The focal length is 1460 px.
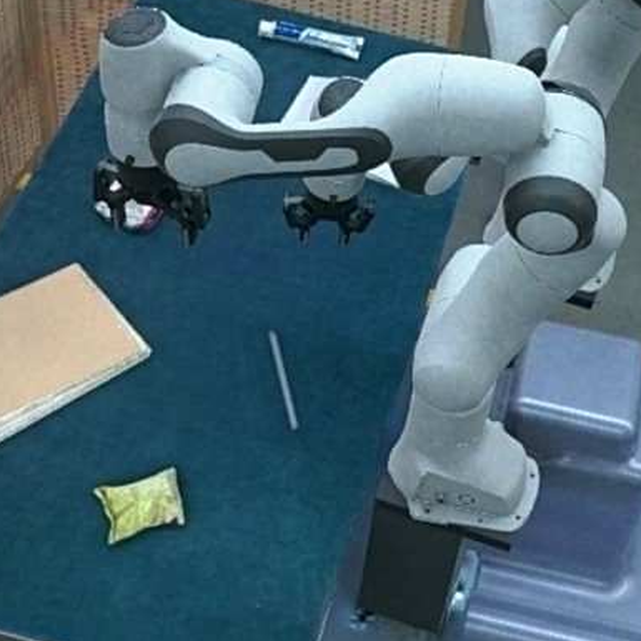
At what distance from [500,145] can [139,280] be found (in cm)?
95.7

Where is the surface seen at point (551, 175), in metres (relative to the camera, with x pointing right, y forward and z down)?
(0.250, 1.569, -0.156)

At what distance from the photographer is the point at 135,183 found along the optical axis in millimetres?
1748

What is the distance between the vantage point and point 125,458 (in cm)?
216.4

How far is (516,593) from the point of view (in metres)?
2.46

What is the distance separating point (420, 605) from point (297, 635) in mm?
384

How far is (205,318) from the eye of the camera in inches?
92.26

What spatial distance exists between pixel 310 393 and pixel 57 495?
0.41 m

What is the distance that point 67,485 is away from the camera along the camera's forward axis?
212.8cm

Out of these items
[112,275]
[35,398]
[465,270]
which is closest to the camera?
[465,270]

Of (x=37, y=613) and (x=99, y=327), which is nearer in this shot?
(x=37, y=613)

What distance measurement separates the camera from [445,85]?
155.6 cm

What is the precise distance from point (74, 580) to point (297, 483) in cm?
35.1

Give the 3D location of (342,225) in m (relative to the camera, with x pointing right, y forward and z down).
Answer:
(0.032, 2.138, -0.139)

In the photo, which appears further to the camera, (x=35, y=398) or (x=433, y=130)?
(x=35, y=398)

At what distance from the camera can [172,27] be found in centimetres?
161.0

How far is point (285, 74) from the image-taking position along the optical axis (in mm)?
2732
